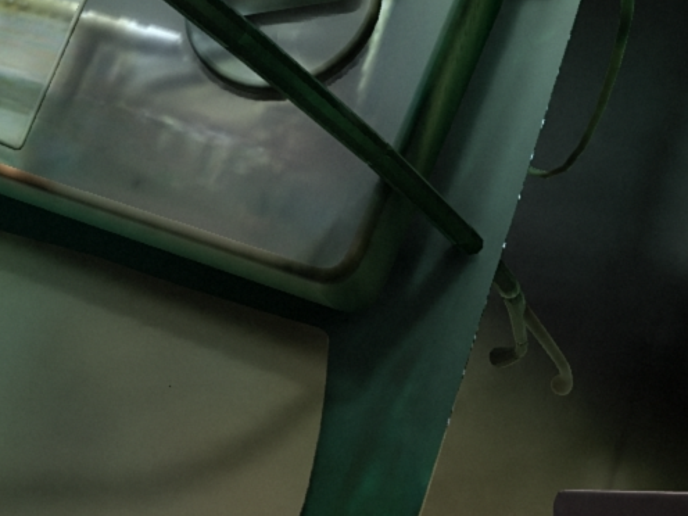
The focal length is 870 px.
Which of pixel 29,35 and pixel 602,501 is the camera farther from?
Pixel 29,35 sits farther back.
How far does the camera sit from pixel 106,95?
Estimated at 6.6 in.
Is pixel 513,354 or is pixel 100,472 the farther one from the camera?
Pixel 513,354, by depth.
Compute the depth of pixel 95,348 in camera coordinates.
Roughly 7.3 in from the viewpoint.
